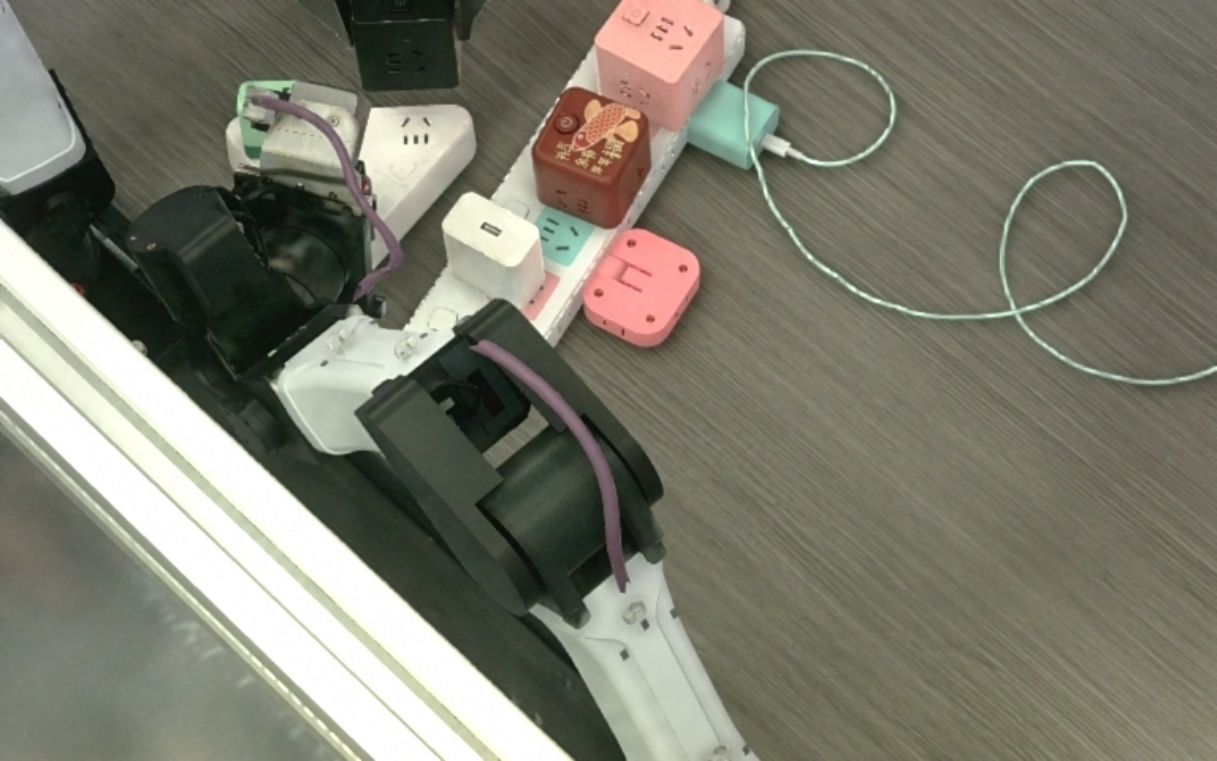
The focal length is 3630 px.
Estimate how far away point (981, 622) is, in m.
2.102
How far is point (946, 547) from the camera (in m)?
2.124
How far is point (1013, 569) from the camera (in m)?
2.116
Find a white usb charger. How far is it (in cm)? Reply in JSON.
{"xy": [487, 260], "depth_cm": 213.1}
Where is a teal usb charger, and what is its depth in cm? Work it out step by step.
Pixel: (724, 132)
Edges: (714, 155), (743, 98)
Size in pixels = √((743 - 714)² + (155 - 98)²) = 64 px
True size ≈ 3.9 cm
Depth = focal length × true size / size in pixels = 3630 × 3.9 / 64 = 221.2 cm
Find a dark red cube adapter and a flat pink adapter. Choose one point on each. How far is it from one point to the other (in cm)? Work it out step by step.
Dark red cube adapter: at (580, 148), depth ≈ 215.2 cm
Flat pink adapter: at (636, 270), depth ≈ 218.9 cm
Difference in the image plane ≈ 7.9 cm
Depth difference = 218.9 - 215.2 = 3.7 cm
Total distance = √(difference in the image plane² + depth difference²) = √(7.9² + 3.7²) = 8.7 cm
